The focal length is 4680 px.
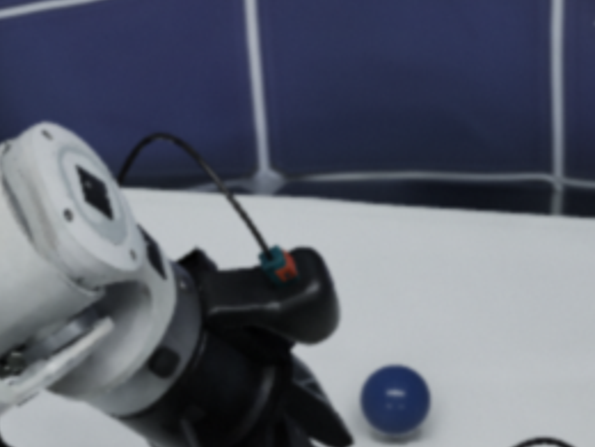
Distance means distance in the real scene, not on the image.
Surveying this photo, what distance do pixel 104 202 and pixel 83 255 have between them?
3.4cm

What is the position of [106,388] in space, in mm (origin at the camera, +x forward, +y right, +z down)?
(2012, -82, 71)

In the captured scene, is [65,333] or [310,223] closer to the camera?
[65,333]

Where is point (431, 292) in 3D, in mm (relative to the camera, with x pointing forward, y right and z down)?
(2345, 67, 34)

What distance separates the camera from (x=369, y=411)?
2.270 metres

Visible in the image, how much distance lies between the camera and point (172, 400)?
2037mm

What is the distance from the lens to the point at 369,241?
2365mm

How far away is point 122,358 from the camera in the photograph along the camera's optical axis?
200.7 centimetres

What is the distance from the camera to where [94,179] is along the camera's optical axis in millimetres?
1971

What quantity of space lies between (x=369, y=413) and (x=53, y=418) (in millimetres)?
156

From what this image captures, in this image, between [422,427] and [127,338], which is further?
[422,427]

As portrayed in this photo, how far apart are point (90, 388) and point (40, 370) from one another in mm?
56

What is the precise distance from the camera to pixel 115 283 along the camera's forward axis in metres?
2.024

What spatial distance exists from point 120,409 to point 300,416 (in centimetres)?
14.9

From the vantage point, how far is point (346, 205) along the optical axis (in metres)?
2.380

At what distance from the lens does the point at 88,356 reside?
2.016 m

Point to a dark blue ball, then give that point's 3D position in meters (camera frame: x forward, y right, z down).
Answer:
(381,400), at (2.265, 0.040, 0.085)
